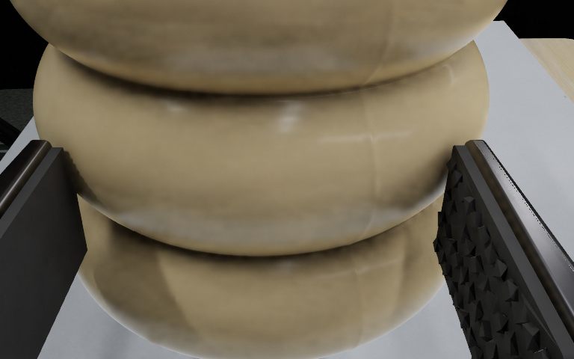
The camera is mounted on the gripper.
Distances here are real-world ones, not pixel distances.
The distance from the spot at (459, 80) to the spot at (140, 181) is 0.06 m.
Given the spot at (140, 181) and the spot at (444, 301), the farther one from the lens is the spot at (444, 301).
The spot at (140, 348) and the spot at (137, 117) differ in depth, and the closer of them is the spot at (137, 117).
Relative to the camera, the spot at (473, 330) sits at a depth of 0.09 m.
